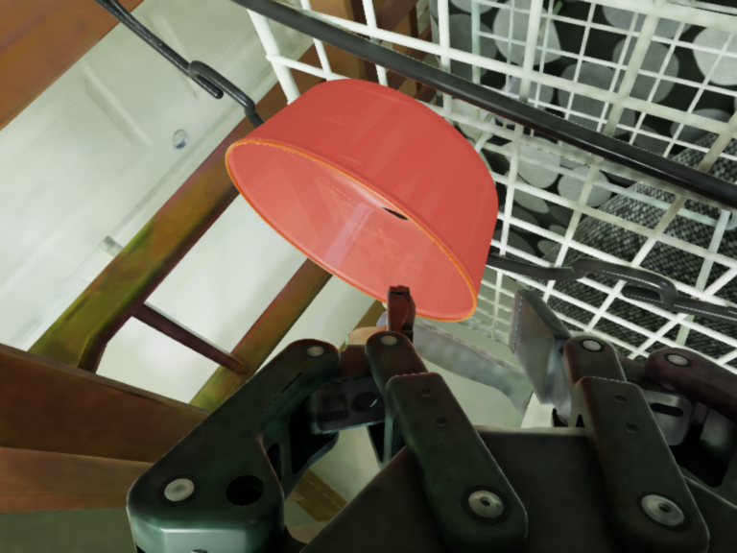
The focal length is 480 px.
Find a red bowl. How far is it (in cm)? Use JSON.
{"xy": [337, 145], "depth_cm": 15.2}
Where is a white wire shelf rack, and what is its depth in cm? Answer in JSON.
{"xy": [547, 24], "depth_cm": 33.7}
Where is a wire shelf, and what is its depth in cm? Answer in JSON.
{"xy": [619, 98], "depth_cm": 12.9}
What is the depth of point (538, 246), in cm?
96.8
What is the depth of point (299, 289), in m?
0.926
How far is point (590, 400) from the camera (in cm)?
9.4
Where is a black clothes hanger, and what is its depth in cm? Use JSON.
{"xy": [618, 150], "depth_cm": 13.7}
